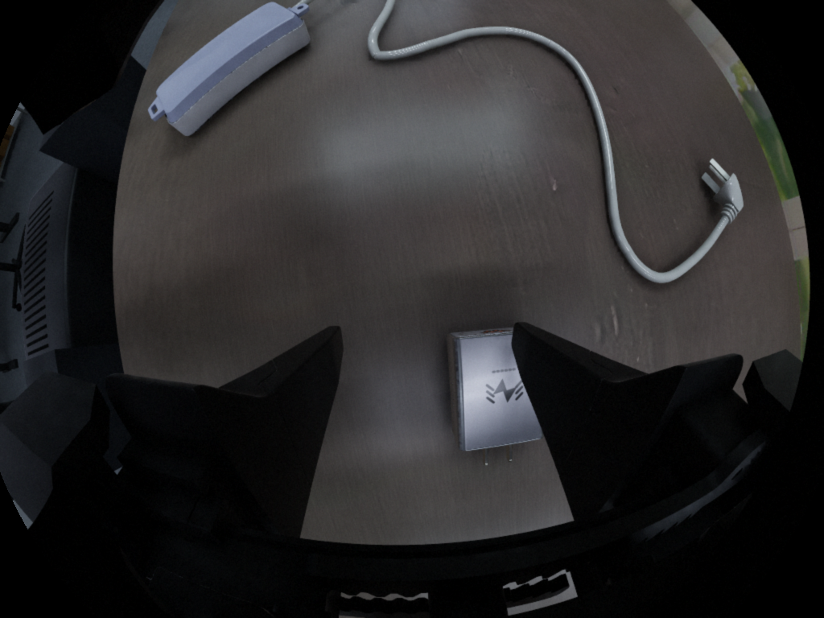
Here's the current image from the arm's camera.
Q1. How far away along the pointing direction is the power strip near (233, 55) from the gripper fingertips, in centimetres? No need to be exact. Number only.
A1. 8

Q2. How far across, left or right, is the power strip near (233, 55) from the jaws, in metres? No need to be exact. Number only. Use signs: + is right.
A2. -0.12

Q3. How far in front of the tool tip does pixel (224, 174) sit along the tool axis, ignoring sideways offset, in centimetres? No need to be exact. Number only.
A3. 8

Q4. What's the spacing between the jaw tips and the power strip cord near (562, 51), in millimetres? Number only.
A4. 228

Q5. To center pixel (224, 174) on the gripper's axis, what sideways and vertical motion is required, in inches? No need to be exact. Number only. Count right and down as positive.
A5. (-5, -3)

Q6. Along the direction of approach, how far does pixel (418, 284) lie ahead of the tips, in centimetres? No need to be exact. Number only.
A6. 5

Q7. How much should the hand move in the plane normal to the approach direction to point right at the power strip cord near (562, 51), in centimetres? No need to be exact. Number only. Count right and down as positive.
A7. (11, -17)

